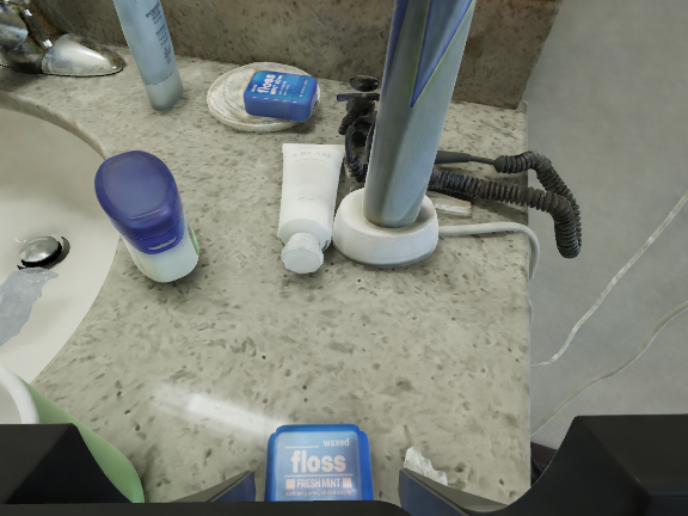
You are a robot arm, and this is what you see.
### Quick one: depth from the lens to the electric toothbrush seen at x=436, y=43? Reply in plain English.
In camera coordinates, the electric toothbrush seen at x=436, y=43 has a depth of 144 millimetres.

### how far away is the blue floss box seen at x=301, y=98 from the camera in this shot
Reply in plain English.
Along the camera's viewing axis, the blue floss box seen at x=301, y=98 is 293 millimetres out.

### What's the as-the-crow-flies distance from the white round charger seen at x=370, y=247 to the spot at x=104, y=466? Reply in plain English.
Taking depth into account, the white round charger seen at x=370, y=247 and the spot at x=104, y=466 are 150 millimetres apart.

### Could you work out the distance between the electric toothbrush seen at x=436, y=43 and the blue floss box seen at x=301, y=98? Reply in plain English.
The direct distance between the electric toothbrush seen at x=436, y=43 and the blue floss box seen at x=301, y=98 works out to 167 millimetres.

